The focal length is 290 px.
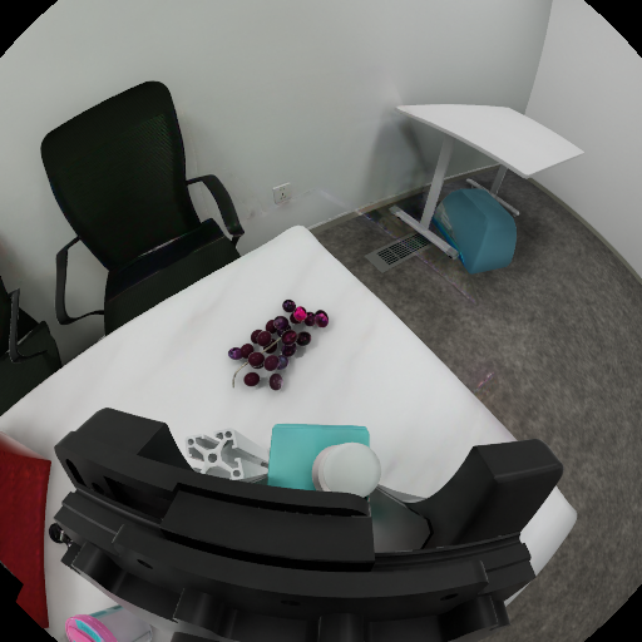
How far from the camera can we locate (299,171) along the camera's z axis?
1.179 meters

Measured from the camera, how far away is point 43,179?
0.530 m

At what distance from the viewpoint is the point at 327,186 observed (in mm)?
1343

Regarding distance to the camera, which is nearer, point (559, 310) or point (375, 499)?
point (375, 499)

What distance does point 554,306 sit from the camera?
1.273 m

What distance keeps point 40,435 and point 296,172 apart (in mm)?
1294

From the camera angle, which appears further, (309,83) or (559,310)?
(559,310)

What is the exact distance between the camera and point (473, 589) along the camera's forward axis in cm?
2.1

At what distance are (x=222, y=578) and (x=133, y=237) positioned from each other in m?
1.036

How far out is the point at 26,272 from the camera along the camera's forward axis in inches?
26.45

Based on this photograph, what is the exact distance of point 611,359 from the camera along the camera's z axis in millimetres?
1070

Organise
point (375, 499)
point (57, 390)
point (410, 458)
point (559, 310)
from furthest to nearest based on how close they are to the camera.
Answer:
point (559, 310) > point (57, 390) > point (410, 458) > point (375, 499)

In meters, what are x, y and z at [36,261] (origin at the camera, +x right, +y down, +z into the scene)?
(-1.077, -0.226, 0.683)

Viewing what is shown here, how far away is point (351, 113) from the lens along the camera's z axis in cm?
106.3

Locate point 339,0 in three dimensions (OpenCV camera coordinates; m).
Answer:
(0.068, -1.202, 0.579)

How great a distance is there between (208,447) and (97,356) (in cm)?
31.6

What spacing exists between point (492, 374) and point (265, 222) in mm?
1257

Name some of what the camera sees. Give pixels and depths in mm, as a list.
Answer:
- dark red grapes (290, 336): 331 mm
